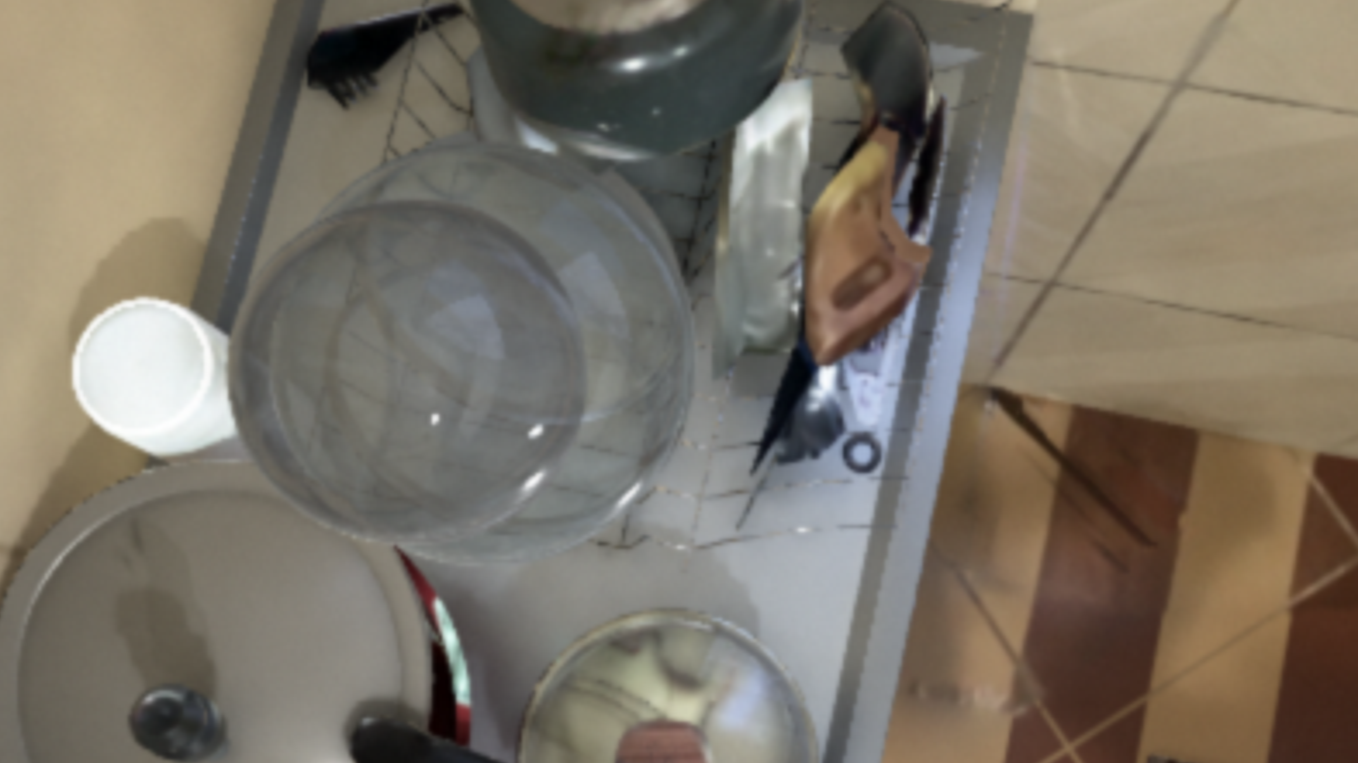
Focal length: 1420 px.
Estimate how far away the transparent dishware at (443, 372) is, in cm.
73.0
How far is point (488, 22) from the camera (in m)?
0.82
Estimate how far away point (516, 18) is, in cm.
80.8
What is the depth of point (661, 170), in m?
1.01
